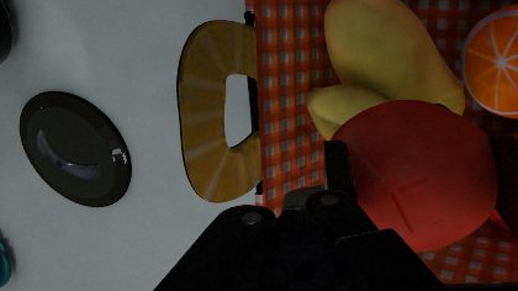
(1) Which way is the round pot lid from the gripper, left or right?
Solution: left
(2) distance from camera to the round pot lid, in inches?
Solution: 17.1
